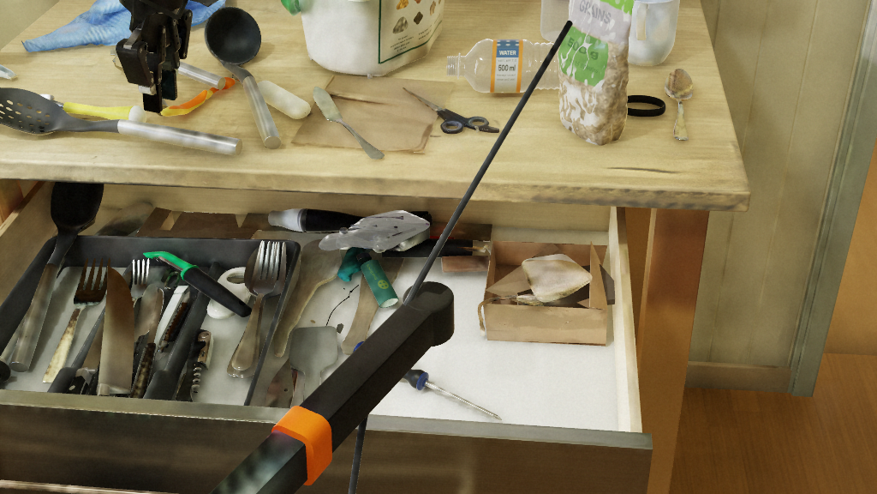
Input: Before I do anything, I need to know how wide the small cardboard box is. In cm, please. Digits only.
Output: 16
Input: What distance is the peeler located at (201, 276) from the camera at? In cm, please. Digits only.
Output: 132
